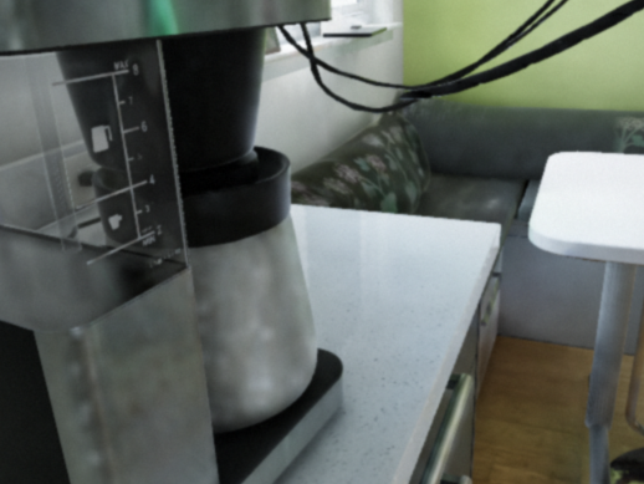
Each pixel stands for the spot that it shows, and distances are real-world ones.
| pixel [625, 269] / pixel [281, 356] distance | 139.5 cm |
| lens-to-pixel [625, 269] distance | 160.6 cm |
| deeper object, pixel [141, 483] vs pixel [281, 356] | pixel [281, 356] |
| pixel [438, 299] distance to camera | 71.5 cm |
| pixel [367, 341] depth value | 63.9 cm |
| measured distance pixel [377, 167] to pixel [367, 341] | 129.2 cm |
